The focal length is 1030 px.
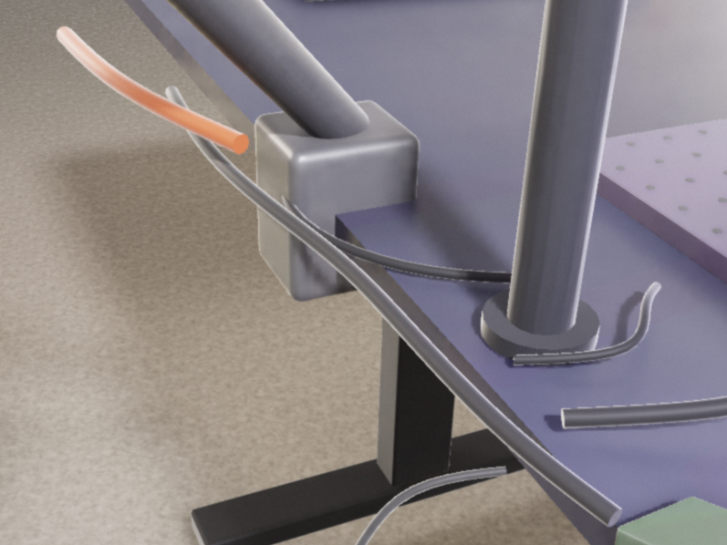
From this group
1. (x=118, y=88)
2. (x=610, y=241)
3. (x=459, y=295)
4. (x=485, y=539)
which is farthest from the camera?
(x=485, y=539)

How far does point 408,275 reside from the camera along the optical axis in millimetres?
461

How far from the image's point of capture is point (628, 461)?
1.159 feet

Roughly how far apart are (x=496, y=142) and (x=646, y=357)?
222mm

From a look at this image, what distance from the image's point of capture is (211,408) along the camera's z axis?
1558 mm

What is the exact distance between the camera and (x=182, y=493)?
1395 mm

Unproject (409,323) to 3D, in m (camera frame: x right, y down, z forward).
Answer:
(0.018, 0.020, 0.397)

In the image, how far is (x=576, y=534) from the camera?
1.340 metres

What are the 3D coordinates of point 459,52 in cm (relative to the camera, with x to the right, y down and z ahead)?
(6.9, -15.9, 74.1)

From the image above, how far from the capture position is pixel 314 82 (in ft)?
1.548

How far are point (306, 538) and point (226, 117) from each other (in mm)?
798

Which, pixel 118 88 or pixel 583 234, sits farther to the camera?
pixel 118 88

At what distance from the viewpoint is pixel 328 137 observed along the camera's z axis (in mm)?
504

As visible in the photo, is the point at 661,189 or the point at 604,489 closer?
the point at 604,489

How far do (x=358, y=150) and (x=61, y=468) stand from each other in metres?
1.074

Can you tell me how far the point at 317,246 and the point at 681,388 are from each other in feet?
0.531

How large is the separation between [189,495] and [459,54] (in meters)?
0.855

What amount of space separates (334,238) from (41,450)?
1119mm

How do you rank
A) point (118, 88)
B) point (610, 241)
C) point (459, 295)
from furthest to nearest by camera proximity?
point (118, 88) > point (610, 241) > point (459, 295)

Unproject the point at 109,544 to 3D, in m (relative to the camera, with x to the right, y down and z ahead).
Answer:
(-0.324, 0.347, 1.310)

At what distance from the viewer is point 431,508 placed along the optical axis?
137.9cm

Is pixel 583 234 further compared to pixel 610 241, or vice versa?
pixel 610 241

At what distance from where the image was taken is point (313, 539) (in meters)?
1.325
